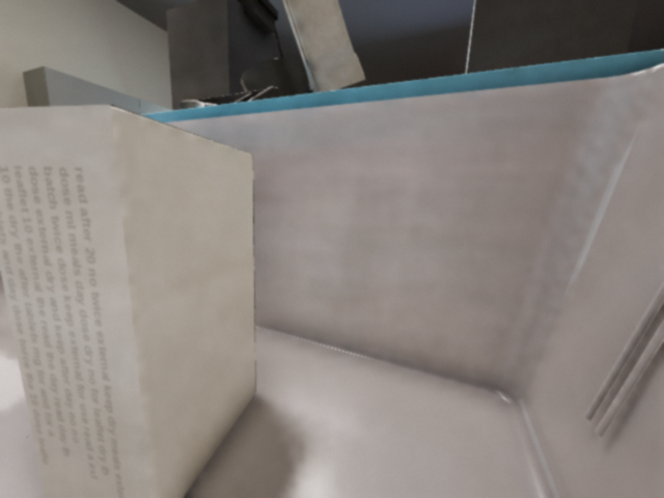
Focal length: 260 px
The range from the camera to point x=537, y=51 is 28.2 cm.
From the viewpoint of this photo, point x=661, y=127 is 5.8 cm away.
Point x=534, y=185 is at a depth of 8.1 cm.
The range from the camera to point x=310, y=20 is 28.7 cm.
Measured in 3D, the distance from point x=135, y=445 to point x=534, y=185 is 11.5 cm.
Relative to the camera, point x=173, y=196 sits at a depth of 4.6 cm.
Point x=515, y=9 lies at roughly 28.4 cm from the camera.
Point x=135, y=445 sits 4.5 cm from the camera.
